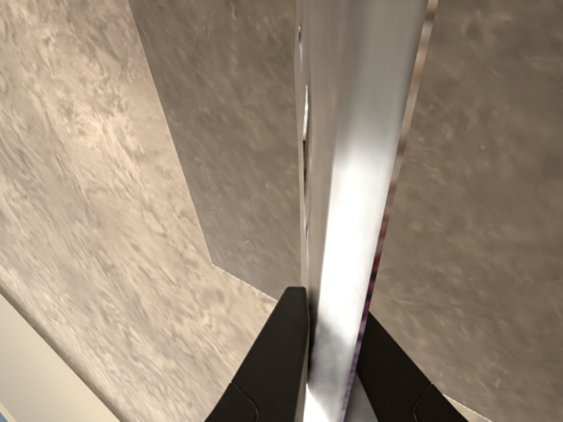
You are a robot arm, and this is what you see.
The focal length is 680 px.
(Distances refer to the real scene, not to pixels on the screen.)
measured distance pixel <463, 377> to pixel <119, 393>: 127.1cm.
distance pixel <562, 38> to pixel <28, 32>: 61.9cm.
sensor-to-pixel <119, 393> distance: 157.1cm.
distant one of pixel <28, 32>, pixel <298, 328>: Pixel <28, 32>.
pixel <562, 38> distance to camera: 26.2cm.
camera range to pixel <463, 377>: 44.4cm.
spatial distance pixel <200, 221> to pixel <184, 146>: 8.6cm.
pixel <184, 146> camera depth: 53.9cm.
